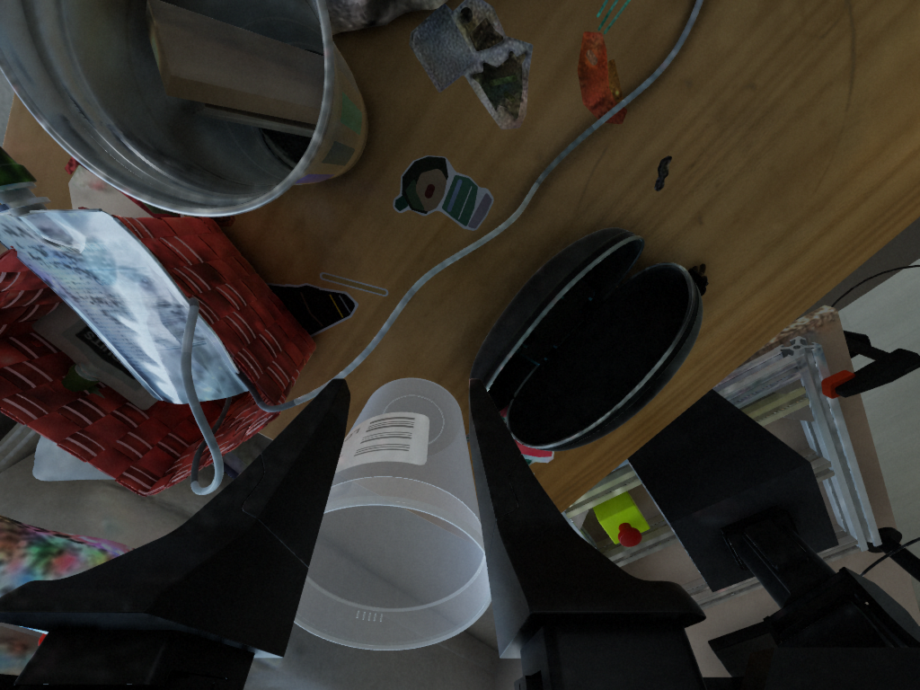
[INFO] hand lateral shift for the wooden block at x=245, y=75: 6.8 cm to the left
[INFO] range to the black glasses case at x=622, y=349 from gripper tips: 18.5 cm
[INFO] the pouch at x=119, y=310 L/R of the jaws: Left
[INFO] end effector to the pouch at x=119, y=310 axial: 5.0 cm
